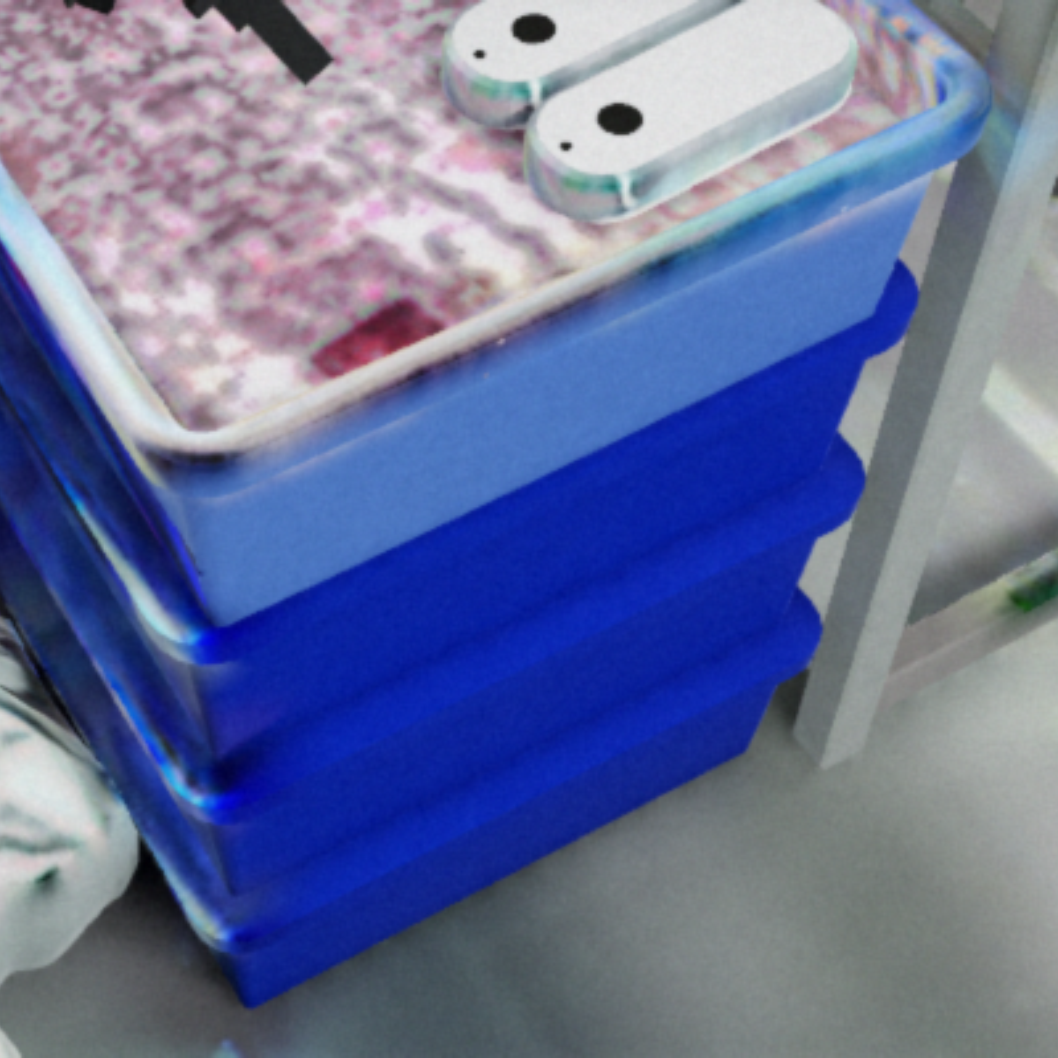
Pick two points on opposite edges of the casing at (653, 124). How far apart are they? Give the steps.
True size ≈ 17.3 cm
Opposite edges: (529, 187), (851, 26)
Size in pixels = √((851 − 529)² + (187 − 26)²) = 360 px
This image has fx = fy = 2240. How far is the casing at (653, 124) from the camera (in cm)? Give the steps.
Depth = focal length × true size ÷ size in pixels = 2240 × 17.3 ÷ 360 = 107.6 cm
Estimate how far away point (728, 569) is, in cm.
123.7
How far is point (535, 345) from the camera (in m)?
0.95
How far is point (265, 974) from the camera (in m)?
1.38
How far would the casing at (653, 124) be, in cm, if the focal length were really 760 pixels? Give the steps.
Depth = focal length × true size ÷ size in pixels = 760 × 17.3 ÷ 360 = 36.5 cm
